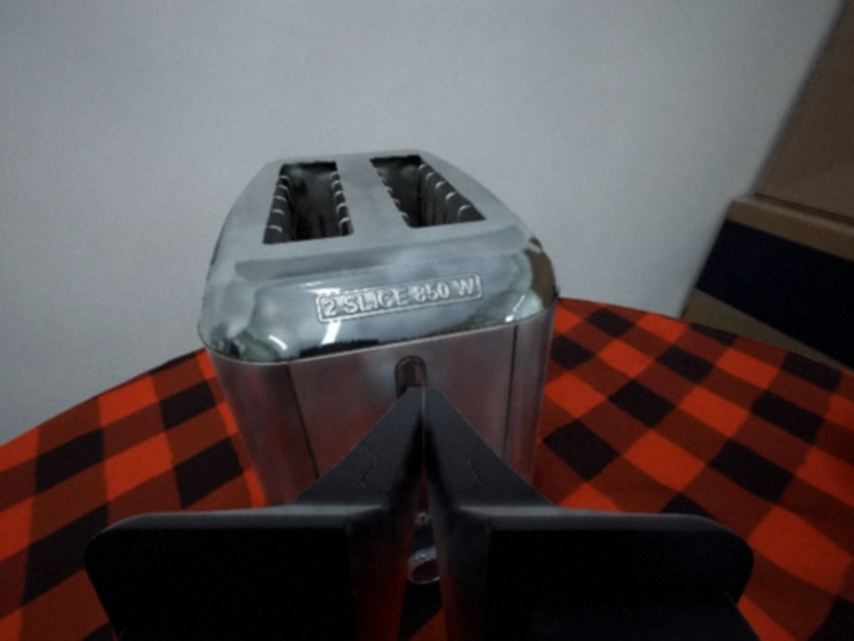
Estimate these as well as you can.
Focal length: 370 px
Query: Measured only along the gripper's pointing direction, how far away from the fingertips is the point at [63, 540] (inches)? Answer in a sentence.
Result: The along-axis distance from the fingertips to the point at [63, 540] works out to 3in.
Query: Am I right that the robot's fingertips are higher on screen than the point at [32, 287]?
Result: No.
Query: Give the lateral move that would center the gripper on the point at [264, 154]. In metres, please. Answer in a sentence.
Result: The lateral shift required before the jaws line up with the point at [264, 154] is 0.17m left.
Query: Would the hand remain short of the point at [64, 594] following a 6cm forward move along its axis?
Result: No.
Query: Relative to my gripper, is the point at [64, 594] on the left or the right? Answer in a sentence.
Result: The point at [64, 594] lies to the gripper's left.
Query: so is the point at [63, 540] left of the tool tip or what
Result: Yes.
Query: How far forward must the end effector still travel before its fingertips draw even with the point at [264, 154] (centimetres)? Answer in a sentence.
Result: The gripper's remaining advance to be level with the point at [264, 154] is 34cm.
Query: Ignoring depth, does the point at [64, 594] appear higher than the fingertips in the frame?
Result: No.
